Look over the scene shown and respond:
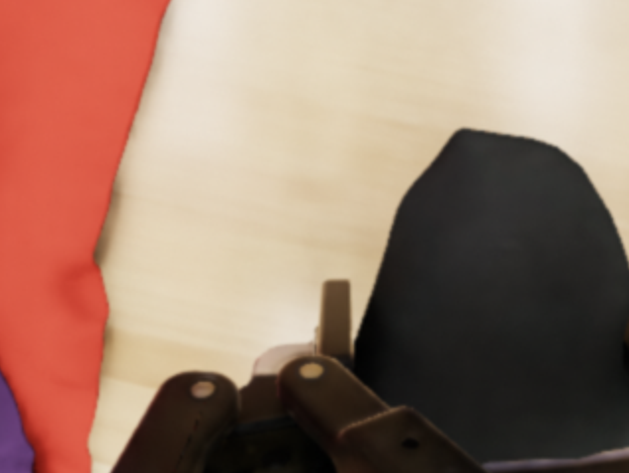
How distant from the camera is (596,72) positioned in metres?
0.21

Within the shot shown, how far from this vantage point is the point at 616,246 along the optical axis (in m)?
0.13

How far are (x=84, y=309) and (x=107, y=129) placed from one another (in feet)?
0.25

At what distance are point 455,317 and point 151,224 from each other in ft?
0.46

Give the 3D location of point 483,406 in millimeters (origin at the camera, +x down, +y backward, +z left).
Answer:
(38, -137, -37)

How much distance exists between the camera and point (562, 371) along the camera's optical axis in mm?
131

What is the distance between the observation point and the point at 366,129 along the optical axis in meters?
0.22

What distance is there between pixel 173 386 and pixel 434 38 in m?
0.15

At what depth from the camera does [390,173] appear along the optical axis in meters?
0.22

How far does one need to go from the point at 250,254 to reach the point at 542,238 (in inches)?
5.26

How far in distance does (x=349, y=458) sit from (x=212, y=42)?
6.27 inches

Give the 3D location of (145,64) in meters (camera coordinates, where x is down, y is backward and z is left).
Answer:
(-0.057, -0.209, 0.057)

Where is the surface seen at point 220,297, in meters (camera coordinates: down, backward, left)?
(0.024, -0.246, 0.036)

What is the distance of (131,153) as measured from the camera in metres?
0.23

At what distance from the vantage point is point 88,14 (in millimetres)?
204

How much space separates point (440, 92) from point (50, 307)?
169 mm

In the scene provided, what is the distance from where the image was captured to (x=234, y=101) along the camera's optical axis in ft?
0.71

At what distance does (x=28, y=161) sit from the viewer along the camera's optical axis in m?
0.22
